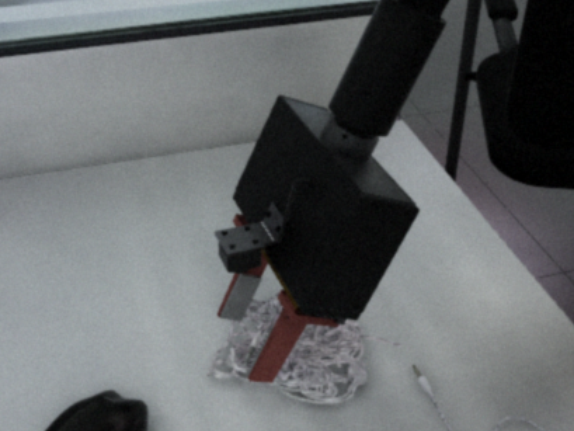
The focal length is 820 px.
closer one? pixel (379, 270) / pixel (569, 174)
Looking at pixel (379, 270) and pixel (569, 174), the camera sits closer to pixel (379, 270).
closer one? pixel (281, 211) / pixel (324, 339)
Looking at pixel (281, 211) and pixel (324, 339), the camera sits closer to pixel (281, 211).
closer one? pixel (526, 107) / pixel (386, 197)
Looking at pixel (526, 107) and pixel (386, 197), the camera sits closer to pixel (386, 197).
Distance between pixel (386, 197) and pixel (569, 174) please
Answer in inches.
Between pixel (386, 197) and pixel (569, 174), the distance is 36.4 inches.
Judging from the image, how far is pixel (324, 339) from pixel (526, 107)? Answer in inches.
The vector from pixel (324, 339) to pixel (526, 107) has a length of 27.3 inches.
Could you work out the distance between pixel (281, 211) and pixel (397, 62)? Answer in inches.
The distance of pixel (281, 211) from pixel (397, 62) is about 5.0 inches.
